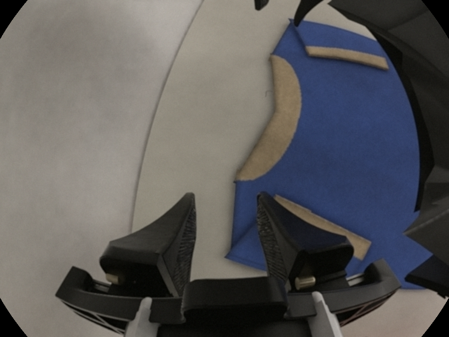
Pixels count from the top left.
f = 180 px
In this image, the spot at pixel column 322, row 197 sits on the gripper's right.
The side-to-side move that centers the gripper on the spot at pixel column 155, row 150 is 8.3 cm to the left.
From the current fingertip position, the spot at pixel column 237, row 101 is reached by moving 1.3 cm to the right, 6.6 cm up and 9.0 cm forward.
Looking down the gripper's axis, the fingertips are behind the spot at pixel column 322, row 197 by 1.6 cm.
Looking down the gripper's axis, the fingertips are behind the spot at pixel column 155, row 150 by 9.1 cm.
